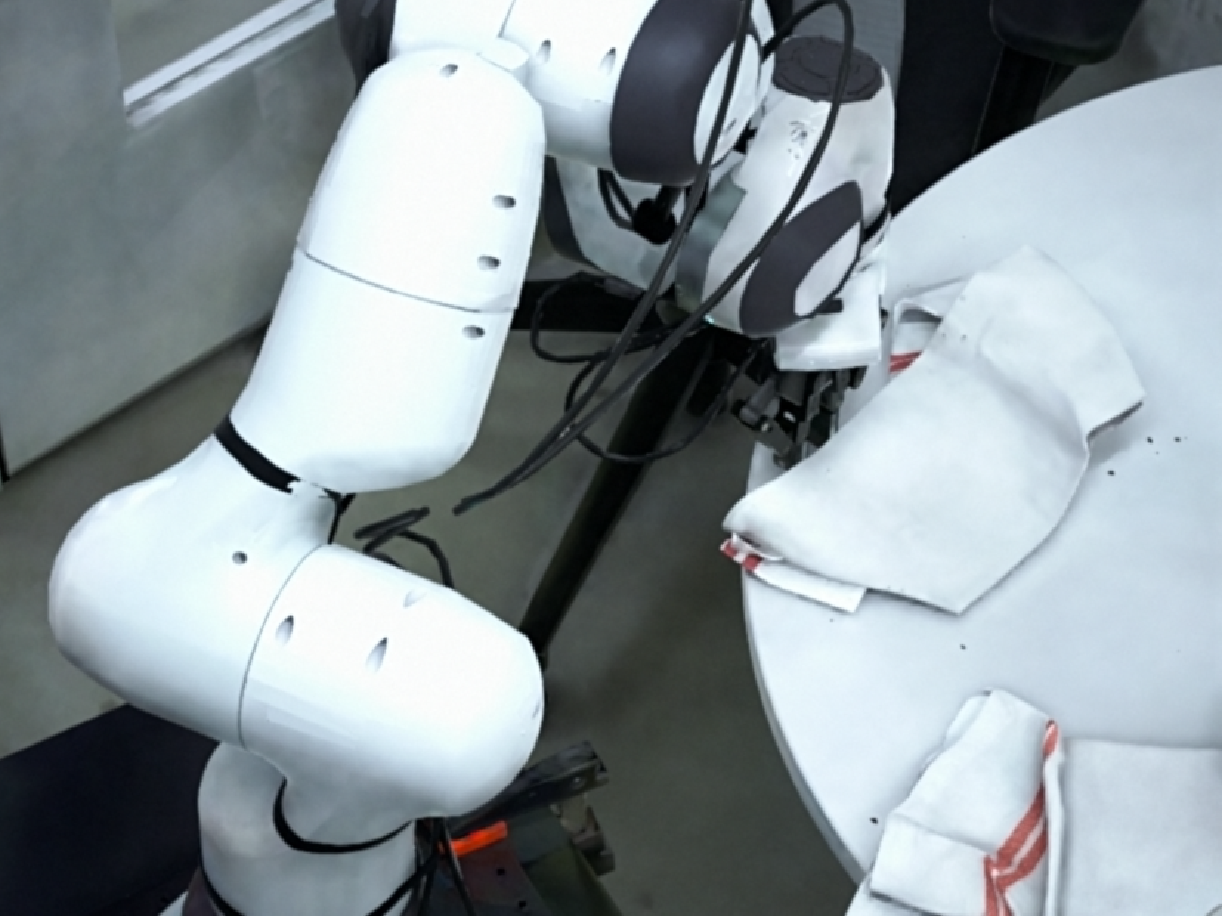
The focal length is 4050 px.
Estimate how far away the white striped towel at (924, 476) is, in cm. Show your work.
Real size ≈ 27.5 cm
Endpoints: (827, 604), (1075, 279)
Size in pixels = √((1075 - 827)² + (604 - 279)²) = 409 px
Depth = focal length × real size / size in pixels = 4050 × 27.5 / 409 = 272.3 cm
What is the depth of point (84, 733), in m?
2.418
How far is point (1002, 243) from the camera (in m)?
2.750
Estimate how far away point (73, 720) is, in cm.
342.5
